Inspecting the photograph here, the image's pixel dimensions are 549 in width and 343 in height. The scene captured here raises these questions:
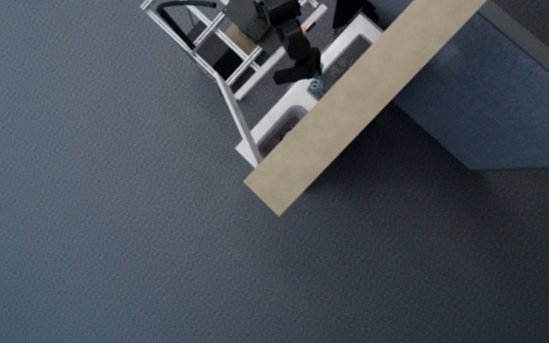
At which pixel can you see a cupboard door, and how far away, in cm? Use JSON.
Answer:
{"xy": [246, 138], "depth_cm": 69.7}

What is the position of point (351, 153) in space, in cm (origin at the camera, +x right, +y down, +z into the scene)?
(43.2, -10.3, 171.1)

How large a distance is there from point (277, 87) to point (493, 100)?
41.56 inches

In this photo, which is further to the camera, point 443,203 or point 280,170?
point 443,203

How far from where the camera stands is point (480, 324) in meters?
1.624

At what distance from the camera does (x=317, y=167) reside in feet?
2.187

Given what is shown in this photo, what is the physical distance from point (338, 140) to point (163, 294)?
160.7cm

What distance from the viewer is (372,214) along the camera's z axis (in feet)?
5.554

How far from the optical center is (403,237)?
167.4 centimetres

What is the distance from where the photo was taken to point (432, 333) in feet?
5.408

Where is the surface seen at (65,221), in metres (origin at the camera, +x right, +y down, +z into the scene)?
(-1.290, 0.310, 1.883)

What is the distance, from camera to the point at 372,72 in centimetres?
65.8

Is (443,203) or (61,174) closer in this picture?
(443,203)

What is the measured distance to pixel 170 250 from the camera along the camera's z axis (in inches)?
71.24

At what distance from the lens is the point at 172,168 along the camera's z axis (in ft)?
5.965

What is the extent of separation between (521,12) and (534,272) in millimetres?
1386

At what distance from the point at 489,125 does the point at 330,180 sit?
0.783 metres

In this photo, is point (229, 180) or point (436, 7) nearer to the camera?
point (436, 7)
